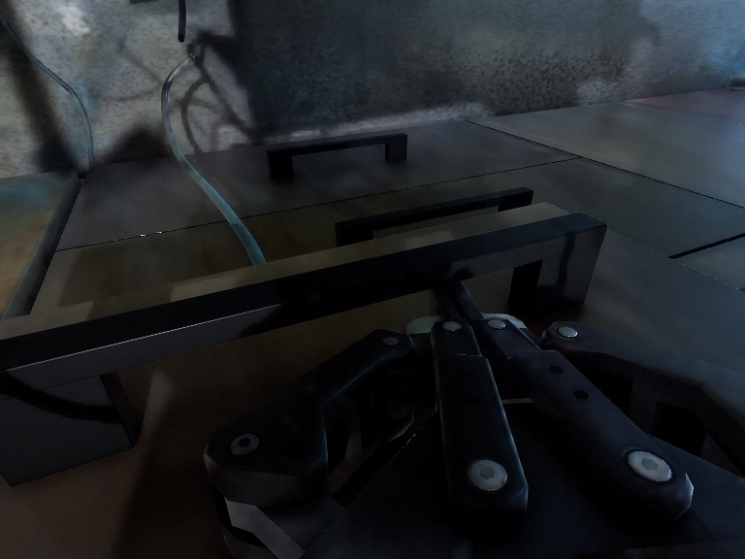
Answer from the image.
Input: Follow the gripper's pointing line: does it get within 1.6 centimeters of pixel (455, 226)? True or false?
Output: False
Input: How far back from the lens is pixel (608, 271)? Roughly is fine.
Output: Roughly 22 centimeters
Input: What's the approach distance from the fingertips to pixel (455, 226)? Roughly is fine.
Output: Roughly 11 centimeters
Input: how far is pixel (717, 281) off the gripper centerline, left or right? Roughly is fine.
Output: 14 centimeters to the right
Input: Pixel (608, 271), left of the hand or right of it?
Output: Right
